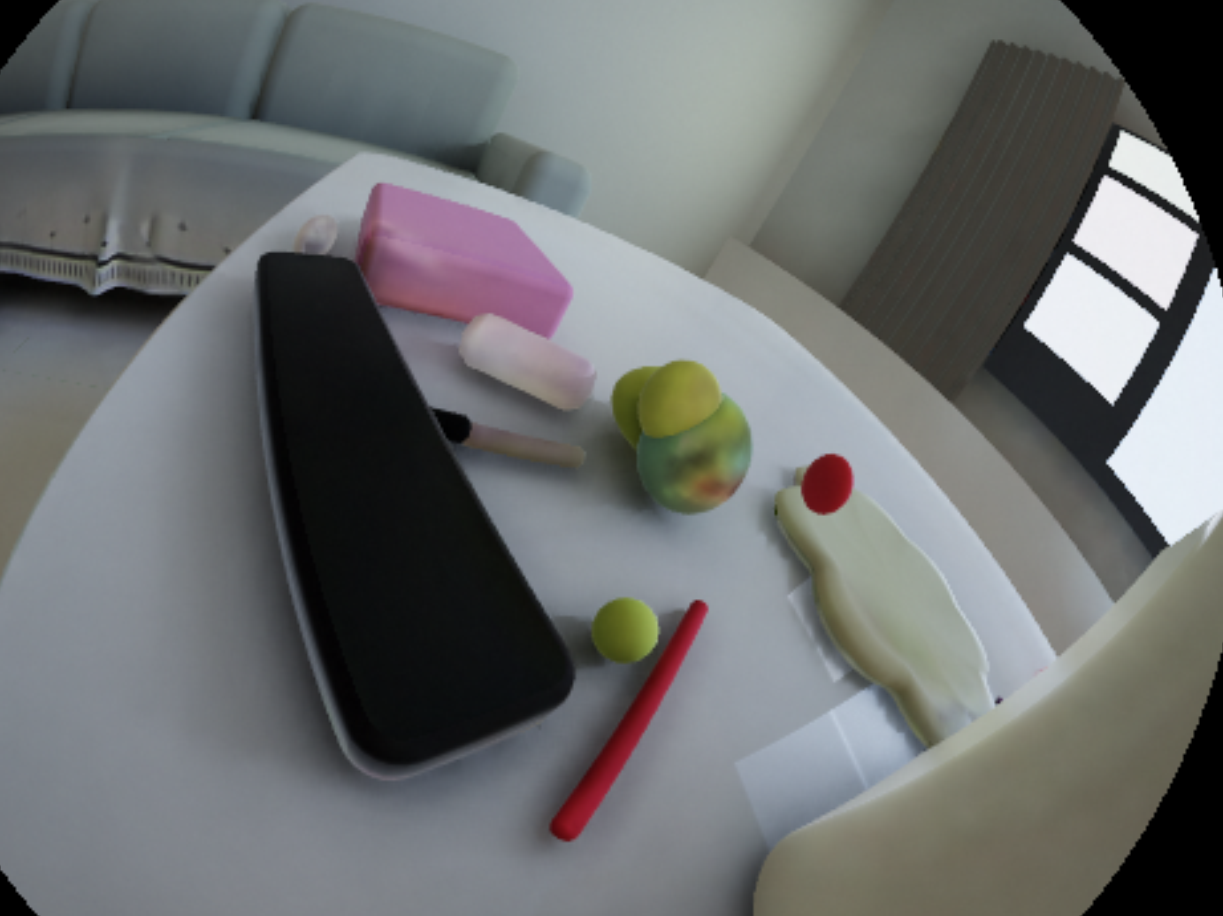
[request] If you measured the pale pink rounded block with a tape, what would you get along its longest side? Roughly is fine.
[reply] 5 cm
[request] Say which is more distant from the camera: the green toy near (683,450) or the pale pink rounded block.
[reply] the pale pink rounded block
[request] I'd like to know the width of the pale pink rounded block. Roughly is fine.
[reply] 2 cm
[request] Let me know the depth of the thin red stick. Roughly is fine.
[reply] 6 cm
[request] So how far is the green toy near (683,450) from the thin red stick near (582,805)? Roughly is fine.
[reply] 9 cm
